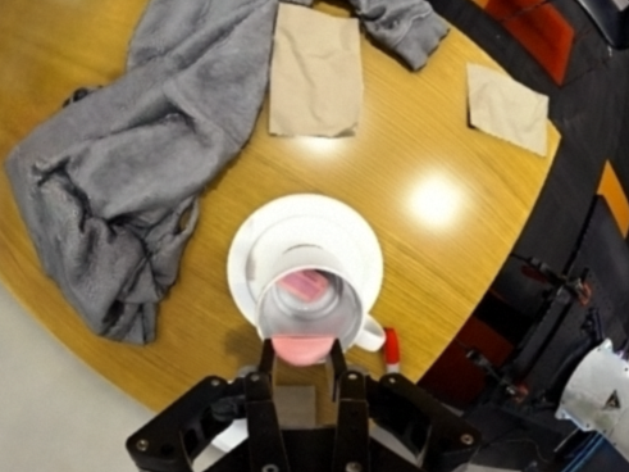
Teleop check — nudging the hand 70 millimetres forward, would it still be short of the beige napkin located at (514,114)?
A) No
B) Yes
B

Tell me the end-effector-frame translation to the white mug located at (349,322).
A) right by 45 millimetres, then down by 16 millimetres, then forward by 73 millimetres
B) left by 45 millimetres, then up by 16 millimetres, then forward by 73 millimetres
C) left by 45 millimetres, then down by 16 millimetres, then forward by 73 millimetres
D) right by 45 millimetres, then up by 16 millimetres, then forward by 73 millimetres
A

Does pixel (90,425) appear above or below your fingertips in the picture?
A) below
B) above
A

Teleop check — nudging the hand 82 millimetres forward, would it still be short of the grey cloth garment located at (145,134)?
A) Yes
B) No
A

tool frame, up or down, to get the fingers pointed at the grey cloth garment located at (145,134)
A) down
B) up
B

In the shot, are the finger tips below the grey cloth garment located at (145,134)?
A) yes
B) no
A

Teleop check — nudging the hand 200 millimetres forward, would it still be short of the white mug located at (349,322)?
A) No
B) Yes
A

